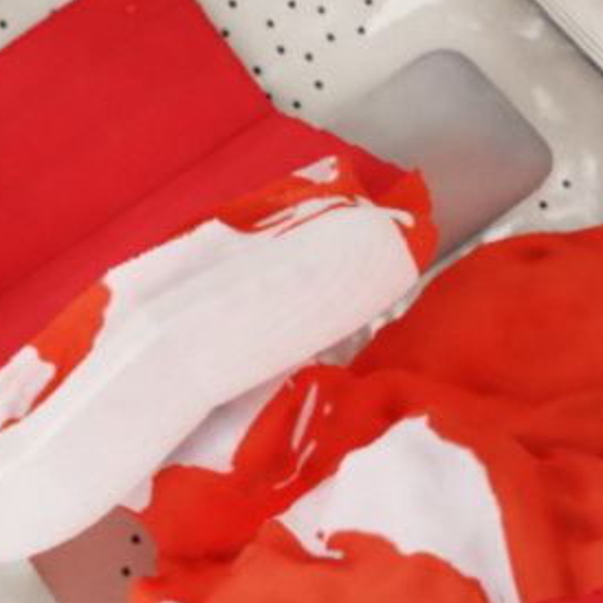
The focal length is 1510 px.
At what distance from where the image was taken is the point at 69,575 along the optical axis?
45.7 centimetres

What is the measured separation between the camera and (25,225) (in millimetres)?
480

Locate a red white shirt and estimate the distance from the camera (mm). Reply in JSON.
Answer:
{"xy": [161, 229], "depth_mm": 458}

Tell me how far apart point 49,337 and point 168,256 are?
3.8 centimetres

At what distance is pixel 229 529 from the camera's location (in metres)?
0.415

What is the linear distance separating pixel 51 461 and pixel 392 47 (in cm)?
21.6

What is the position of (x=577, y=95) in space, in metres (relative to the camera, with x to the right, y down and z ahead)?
(0.089, -0.067, 0.500)

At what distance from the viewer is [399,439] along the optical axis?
1.161ft

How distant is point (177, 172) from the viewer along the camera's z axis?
1.595 ft

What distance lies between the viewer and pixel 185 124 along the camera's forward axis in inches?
19.26

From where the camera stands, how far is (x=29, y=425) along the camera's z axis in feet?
1.196

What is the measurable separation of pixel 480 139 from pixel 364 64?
0.049 m

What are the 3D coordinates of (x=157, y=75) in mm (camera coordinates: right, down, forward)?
(-47, -74, 492)

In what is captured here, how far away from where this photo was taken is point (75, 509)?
1.179ft
